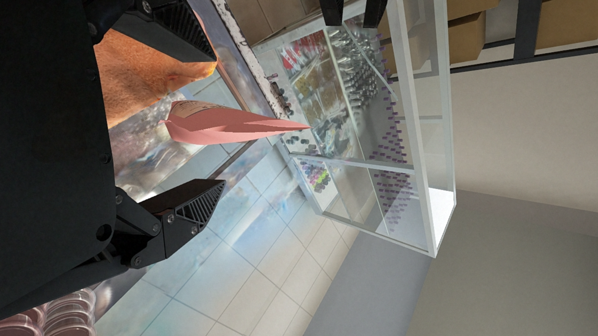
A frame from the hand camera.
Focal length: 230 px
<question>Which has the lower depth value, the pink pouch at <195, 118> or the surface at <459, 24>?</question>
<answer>the pink pouch at <195, 118></answer>
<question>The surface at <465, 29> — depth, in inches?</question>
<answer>54.3 in</answer>
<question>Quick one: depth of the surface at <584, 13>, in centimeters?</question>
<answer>108.2 cm</answer>
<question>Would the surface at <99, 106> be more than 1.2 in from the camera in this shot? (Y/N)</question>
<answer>Y</answer>
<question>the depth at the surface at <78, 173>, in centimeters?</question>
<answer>6.1 cm</answer>
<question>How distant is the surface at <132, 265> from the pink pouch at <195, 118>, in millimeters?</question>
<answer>163 mm</answer>
